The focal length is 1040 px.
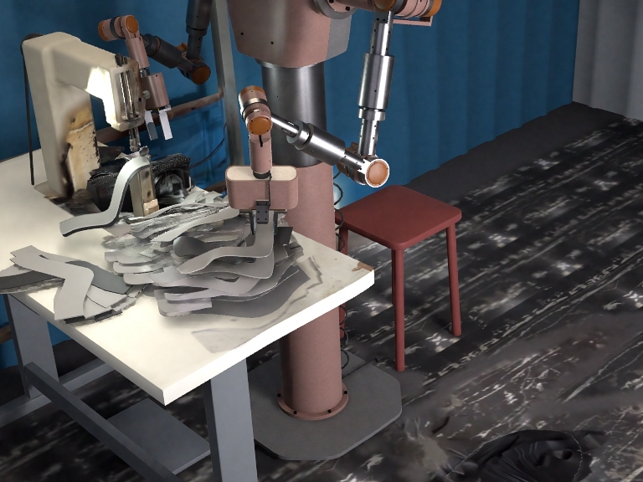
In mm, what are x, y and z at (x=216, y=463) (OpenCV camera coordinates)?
(-236, 499, 2343)

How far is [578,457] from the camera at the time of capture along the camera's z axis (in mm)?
2823

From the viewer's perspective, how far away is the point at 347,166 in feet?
7.473

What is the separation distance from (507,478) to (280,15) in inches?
52.32

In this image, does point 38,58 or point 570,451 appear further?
point 570,451

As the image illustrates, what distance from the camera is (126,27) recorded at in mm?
2655

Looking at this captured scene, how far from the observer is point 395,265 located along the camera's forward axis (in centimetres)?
306.9

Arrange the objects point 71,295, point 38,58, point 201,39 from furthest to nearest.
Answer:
point 201,39, point 38,58, point 71,295

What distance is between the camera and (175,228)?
2323 mm

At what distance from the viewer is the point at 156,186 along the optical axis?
2.573m

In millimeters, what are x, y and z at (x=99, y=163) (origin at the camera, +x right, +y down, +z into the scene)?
(-578, -201, 2716)

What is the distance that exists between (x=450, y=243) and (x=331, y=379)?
0.585 metres

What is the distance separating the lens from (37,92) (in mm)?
2595

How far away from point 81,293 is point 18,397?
3.433ft

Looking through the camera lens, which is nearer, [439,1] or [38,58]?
[439,1]

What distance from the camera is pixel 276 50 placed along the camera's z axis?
2.444 m

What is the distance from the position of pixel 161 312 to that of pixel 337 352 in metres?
0.885

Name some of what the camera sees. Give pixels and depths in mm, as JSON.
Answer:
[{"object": "sewing machine", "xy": [55, 97], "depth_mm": 2562}, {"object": "stool", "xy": [391, 220], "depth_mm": 3138}]
